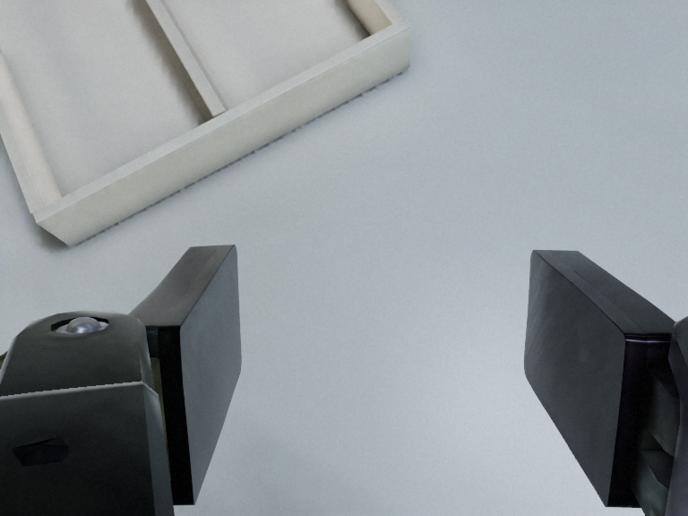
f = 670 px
**Question:** how far away is point (474, 229) from the camera in this shot
**Answer:** 28.2 centimeters.

**Question:** Measure how far point (541, 423) and point (474, 229) are from each other.
**Answer:** 8.3 centimeters.

**Question:** How far away from the viewer does point (541, 423) sit?
**Answer:** 24.6 centimeters.

**Question:** How far does point (481, 176) lie from the point of view of this shot?
**Answer:** 29.2 centimeters.

**Question:** I'd like the distance from the camera to point (352, 367).
**Answer:** 26.4 centimeters.

